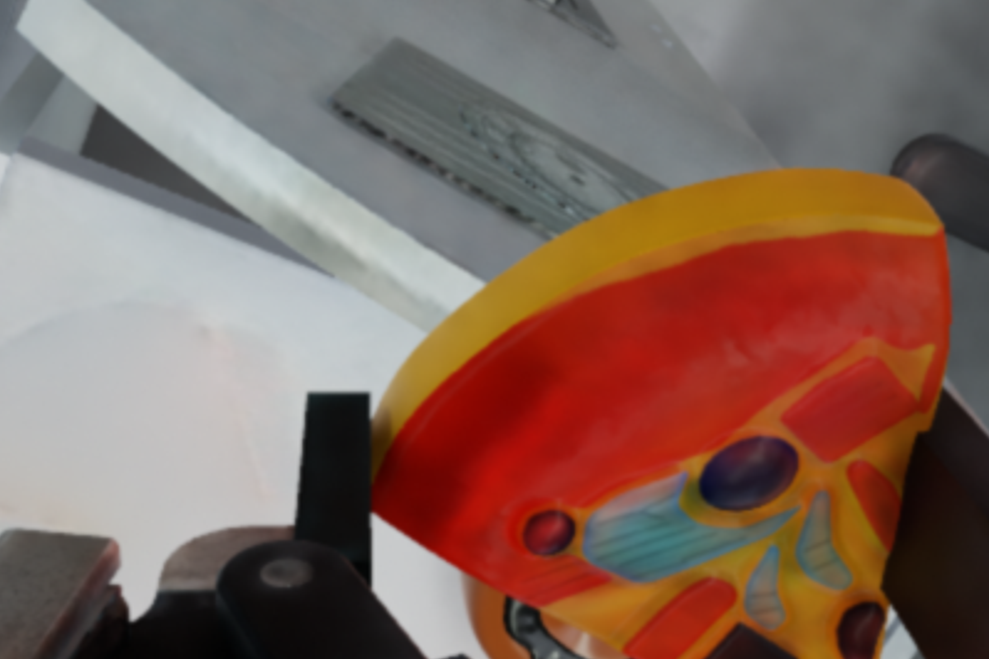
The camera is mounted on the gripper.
Question: How far should the end effector advance along its axis to be level with the long white panel near [452, 137], in centimeters? Roughly is fine.
Answer: Roughly 17 cm.

Question: Which way is the long white panel near [452, 137] from the fingertips, left or right, and how far, in centimeters? Roughly is fine.
Answer: 1 cm left.

